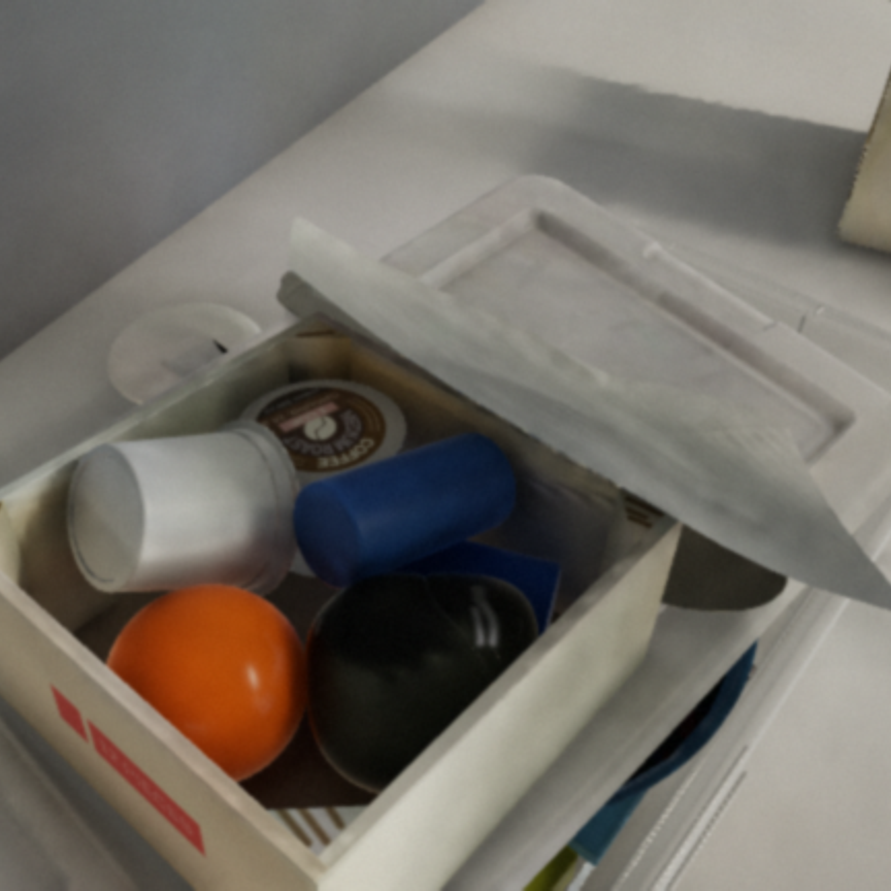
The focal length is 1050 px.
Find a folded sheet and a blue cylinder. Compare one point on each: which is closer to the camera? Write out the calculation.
Folded sheet: pixel (677, 436), depth ≈ 31.0 cm
Blue cylinder: pixel (335, 516), depth ≈ 26.0 cm
Comparison: 26.0 < 31.0
Closer: blue cylinder
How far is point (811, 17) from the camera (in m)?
0.854
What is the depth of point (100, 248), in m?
0.593
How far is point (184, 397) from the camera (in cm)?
29.3
